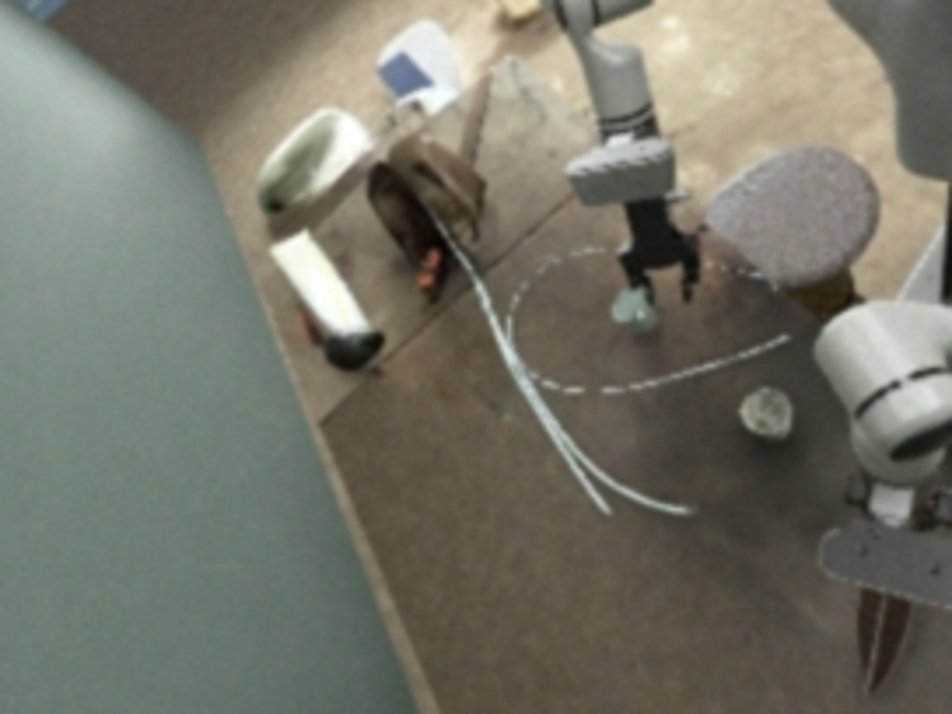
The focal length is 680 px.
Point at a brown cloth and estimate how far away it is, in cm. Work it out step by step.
Location: (407, 225)
Opposite edges: (385, 226), (473, 168)
Apparent size = sqrt((473 - 385)**2 + (226 - 168)**2) = 105 px
Real size ~ 18.0 cm
Depth = focal length * real size / apparent size = 680 * 18.0 / 105 = 116.6 cm
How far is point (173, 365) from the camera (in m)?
1.882
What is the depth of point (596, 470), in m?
0.863
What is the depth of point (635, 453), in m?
0.861
